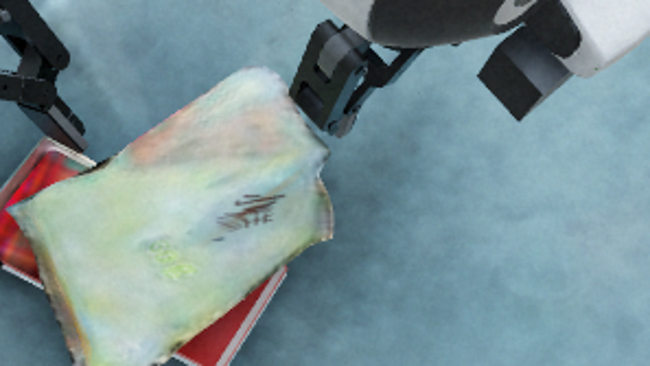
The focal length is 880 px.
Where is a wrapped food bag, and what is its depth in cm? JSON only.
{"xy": [254, 172], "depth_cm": 48.0}
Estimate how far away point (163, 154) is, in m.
0.47
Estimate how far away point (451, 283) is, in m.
0.56
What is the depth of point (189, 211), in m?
0.46
